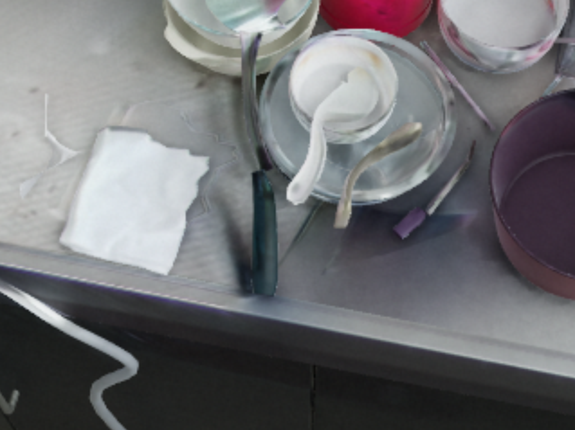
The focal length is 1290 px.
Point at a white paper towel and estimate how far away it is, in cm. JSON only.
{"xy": [148, 231], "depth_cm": 124.7}
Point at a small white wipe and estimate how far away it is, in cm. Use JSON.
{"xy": [56, 157], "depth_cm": 127.3}
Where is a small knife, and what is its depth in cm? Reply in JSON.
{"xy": [440, 195], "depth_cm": 128.4}
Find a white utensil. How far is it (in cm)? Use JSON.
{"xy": [354, 94], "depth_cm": 127.6}
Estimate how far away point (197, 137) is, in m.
1.30
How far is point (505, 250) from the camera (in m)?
1.25
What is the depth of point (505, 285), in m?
1.26
